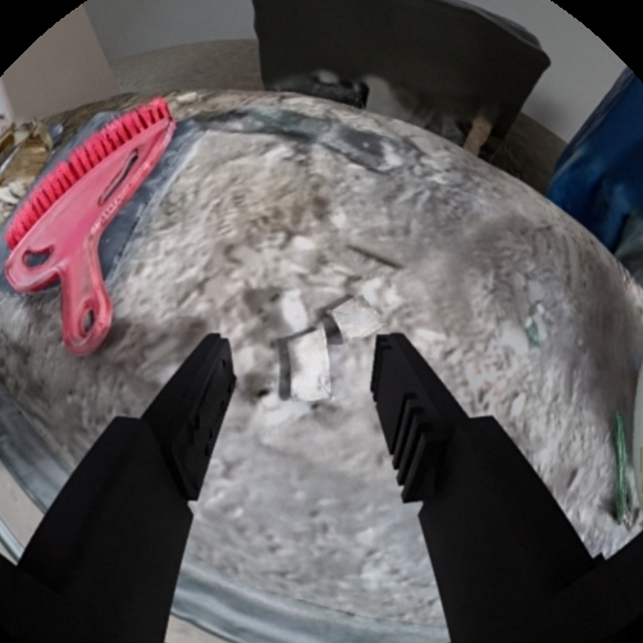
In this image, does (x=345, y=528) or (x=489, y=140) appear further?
(x=489, y=140)

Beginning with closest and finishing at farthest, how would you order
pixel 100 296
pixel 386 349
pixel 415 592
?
pixel 386 349
pixel 415 592
pixel 100 296

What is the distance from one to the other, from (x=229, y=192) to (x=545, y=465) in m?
0.246

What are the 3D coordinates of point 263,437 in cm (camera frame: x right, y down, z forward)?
(-2.5, 4.9, 11.5)

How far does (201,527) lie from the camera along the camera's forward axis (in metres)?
0.098

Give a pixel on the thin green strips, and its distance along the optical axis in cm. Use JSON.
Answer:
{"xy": [620, 459], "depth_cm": 10.6}

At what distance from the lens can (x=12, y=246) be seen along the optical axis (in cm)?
13.1

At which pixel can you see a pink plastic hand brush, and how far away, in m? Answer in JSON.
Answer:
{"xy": [76, 233], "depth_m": 0.134}

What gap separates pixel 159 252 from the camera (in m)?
0.146

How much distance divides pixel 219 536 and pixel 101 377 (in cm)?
9.7

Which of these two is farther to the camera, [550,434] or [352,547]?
[550,434]

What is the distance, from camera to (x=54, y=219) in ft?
0.455

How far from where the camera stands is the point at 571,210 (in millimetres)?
785

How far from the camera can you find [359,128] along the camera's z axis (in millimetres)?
175

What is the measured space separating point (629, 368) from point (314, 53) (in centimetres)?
132.1

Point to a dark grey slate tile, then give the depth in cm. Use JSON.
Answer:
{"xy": [114, 241], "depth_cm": 14.1}

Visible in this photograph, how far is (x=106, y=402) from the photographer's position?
0.112 meters

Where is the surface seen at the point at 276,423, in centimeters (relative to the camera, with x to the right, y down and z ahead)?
(-2.0, 4.4, 11.9)

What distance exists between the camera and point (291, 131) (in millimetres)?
176

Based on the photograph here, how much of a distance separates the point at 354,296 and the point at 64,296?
16.3 cm
